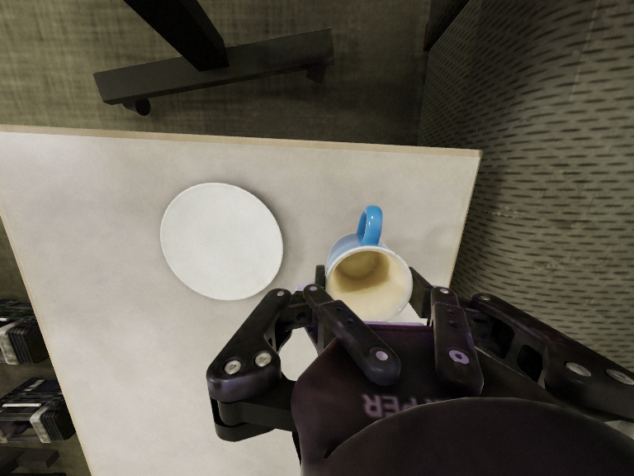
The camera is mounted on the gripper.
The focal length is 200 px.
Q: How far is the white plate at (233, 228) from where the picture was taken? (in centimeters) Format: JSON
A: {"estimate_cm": 24}
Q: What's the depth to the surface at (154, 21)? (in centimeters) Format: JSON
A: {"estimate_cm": 36}
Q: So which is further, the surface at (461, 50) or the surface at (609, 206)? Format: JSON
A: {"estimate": "surface at (461, 50)"}
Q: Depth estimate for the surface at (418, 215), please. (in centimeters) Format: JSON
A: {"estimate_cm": 23}
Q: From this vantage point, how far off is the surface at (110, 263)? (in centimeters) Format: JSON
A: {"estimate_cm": 26}
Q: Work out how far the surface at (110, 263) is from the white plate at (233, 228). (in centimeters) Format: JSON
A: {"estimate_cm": 17}
